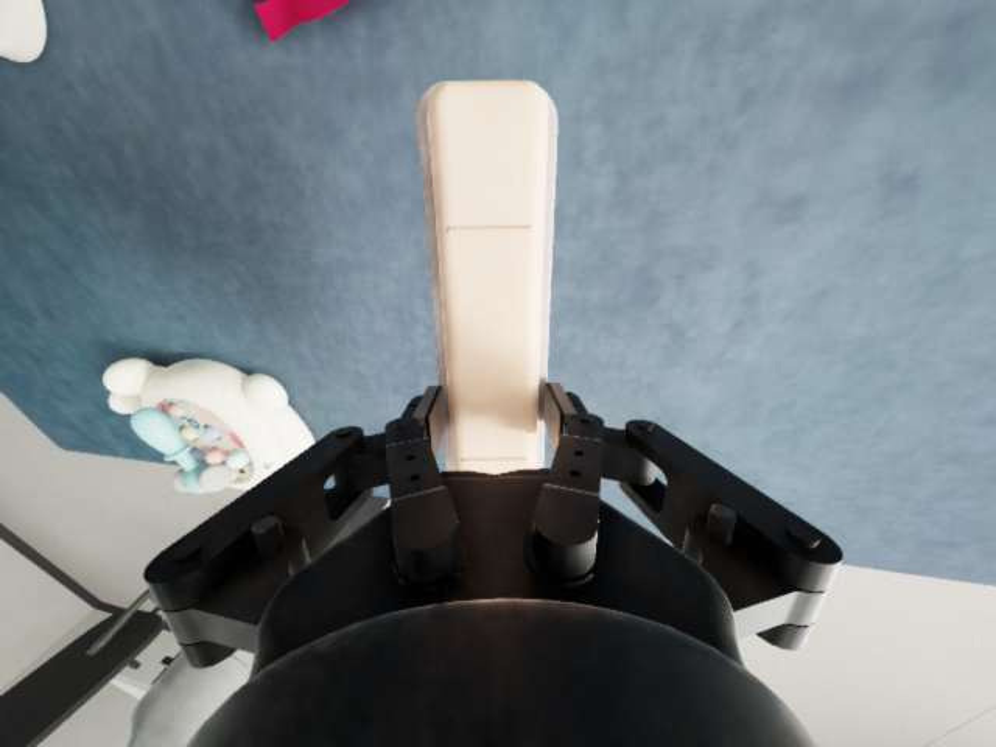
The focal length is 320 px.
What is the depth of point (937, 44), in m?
0.162
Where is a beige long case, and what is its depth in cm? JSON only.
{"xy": [484, 192], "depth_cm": 11.3}
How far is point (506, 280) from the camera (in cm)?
12.3
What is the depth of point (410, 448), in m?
0.089
